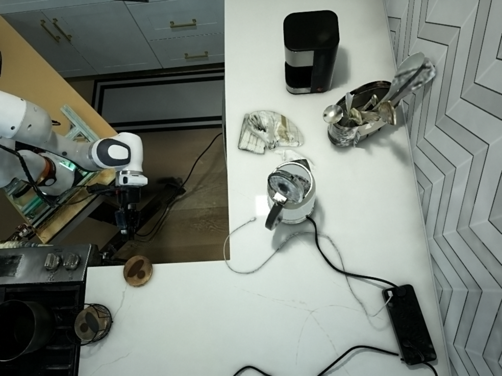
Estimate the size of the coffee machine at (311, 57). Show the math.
Actual span ≈ 28.0 cm
Edge pixels: (310, 11), (313, 93)
Apparent span = √((313 - 310)² + (93 - 11)²) = 82 px
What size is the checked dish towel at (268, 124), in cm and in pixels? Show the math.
Actual span ≈ 18.0 cm
Edge pixels: (255, 111), (290, 145)
Apparent span = √((290 - 255)² + (145 - 111)²) = 49 px
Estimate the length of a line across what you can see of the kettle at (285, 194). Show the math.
Actual span ≈ 14.1 cm
Edge pixels: (266, 193), (315, 196)
Apparent span = √((315 - 266)² + (196 - 193)²) = 49 px
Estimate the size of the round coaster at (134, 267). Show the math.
Actual span ≈ 10.1 cm
Edge pixels: (126, 282), (148, 260)
Apparent span = √((148 - 126)² + (282 - 260)²) = 31 px
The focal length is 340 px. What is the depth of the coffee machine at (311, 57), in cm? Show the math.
Depth = focal length · actual span / apparent span = 340 · 28.0 / 82 = 116.1 cm
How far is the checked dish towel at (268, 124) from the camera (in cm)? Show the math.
Depth = focal length · actual span / apparent span = 340 · 18.0 / 49 = 124.9 cm
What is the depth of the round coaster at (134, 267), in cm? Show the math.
Depth = focal length · actual span / apparent span = 340 · 10.1 / 31 = 110.8 cm
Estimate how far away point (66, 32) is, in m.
1.959
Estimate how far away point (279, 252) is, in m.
1.119
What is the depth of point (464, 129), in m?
0.820
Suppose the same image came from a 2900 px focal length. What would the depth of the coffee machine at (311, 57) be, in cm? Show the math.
Depth = focal length · actual span / apparent span = 2900 · 28.0 / 82 = 990.2 cm
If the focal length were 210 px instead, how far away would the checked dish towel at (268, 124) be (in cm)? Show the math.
Depth = focal length · actual span / apparent span = 210 · 18.0 / 49 = 77.1 cm
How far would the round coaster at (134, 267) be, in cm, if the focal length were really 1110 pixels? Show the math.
Depth = focal length · actual span / apparent span = 1110 · 10.1 / 31 = 361.6 cm
